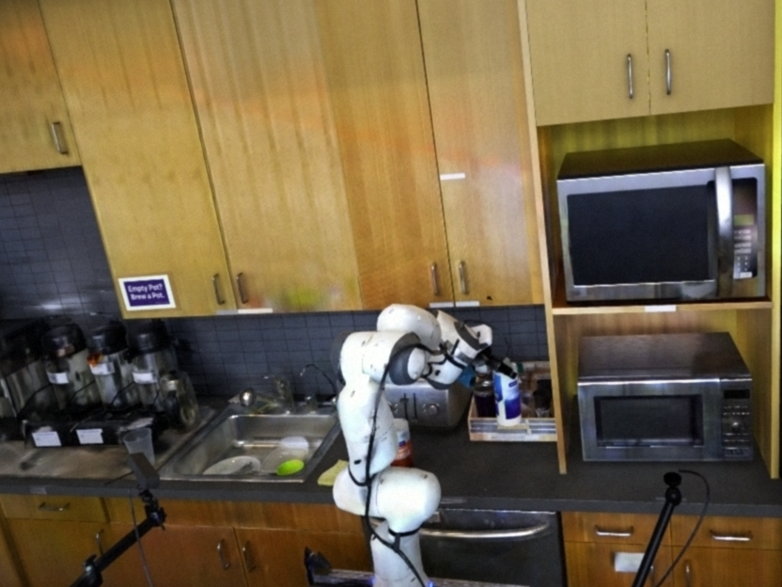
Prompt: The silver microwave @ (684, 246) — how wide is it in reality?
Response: 0.51 m.

